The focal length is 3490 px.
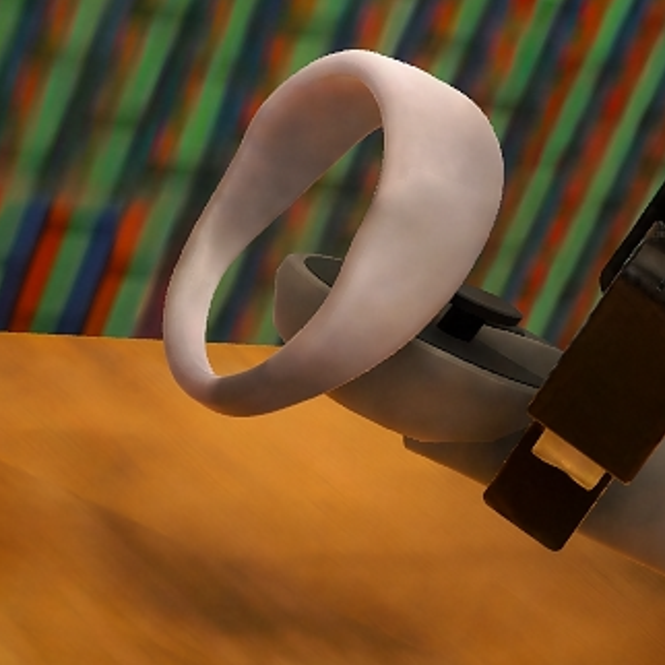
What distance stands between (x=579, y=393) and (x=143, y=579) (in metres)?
0.136

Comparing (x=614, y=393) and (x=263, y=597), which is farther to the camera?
(x=263, y=597)

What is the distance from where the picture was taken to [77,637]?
770mm

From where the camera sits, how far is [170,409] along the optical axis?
0.910 m

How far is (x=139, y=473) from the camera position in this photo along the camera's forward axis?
86.5 cm

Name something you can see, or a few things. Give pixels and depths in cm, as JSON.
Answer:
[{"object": "controller", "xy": [376, 345], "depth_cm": 75.8}]

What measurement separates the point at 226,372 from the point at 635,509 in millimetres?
191

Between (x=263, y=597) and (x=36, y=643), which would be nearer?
(x=36, y=643)

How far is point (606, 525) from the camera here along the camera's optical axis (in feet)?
2.604

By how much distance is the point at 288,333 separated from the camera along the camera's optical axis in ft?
2.626

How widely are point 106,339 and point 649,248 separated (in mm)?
269

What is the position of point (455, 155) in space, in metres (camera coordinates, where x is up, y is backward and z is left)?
(0.039, -0.765, -0.027)

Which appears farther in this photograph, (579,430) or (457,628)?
(457,628)

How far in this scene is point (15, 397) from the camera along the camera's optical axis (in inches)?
34.48

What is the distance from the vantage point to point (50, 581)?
31.10 inches

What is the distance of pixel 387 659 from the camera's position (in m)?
0.827

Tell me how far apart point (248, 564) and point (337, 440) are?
102 mm

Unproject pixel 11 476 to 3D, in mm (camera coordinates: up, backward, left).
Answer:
(-34, -833, 77)
